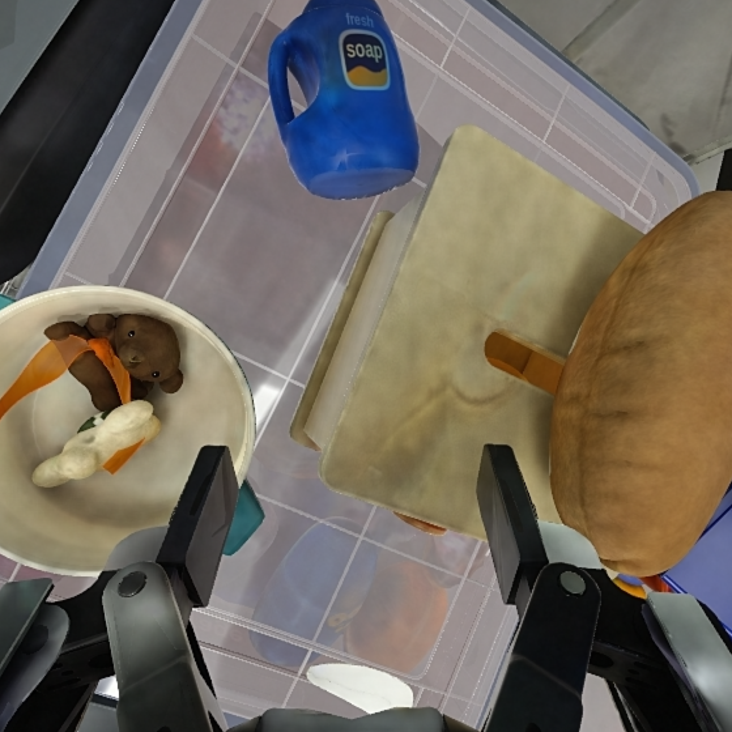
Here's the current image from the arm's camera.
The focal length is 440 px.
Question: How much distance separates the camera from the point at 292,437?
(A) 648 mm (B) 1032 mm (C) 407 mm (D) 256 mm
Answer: D

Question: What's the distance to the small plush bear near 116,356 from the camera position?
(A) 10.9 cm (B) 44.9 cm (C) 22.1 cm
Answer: C

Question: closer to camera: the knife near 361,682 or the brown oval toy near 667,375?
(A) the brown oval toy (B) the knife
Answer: A

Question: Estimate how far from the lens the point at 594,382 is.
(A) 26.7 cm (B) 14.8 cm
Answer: B

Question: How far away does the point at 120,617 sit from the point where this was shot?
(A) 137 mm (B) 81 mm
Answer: B

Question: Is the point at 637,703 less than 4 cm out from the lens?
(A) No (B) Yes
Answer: A

